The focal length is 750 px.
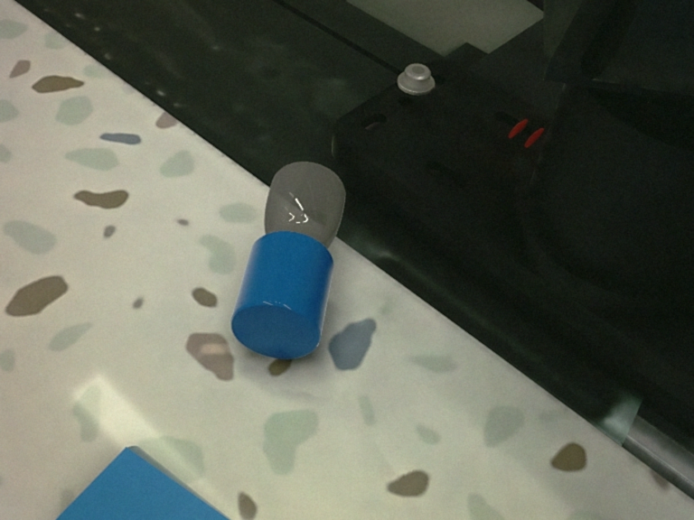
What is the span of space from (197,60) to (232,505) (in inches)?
7.96

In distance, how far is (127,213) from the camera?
272 mm

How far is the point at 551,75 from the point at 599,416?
106 mm

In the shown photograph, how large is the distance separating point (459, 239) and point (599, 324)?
0.168 ft

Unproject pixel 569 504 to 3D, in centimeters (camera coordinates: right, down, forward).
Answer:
(6.2, 6.9, 21.2)

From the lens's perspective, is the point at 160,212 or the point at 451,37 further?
the point at 451,37

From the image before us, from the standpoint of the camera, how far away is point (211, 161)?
0.293 m

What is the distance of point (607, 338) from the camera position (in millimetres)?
222

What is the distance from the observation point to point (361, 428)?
22.2 cm

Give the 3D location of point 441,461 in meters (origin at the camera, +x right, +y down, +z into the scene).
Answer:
(0.027, 0.058, 0.217)

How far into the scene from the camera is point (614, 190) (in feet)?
0.650

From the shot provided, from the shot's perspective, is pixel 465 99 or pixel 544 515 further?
pixel 465 99

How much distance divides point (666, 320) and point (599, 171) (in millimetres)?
54

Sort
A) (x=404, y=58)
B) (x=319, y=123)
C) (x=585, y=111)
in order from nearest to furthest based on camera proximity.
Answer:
(x=585, y=111), (x=319, y=123), (x=404, y=58)

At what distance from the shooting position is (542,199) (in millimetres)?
225

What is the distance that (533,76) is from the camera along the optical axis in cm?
30.6

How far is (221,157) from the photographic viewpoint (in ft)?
0.968

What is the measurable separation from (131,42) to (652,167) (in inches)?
9.40

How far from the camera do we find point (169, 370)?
23.0 centimetres

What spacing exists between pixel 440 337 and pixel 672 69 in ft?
0.400

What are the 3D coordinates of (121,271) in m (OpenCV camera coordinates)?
(-0.076, 0.004, 0.254)

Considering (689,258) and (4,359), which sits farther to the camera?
(4,359)

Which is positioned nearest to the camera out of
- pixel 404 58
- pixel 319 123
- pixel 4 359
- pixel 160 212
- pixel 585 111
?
pixel 585 111
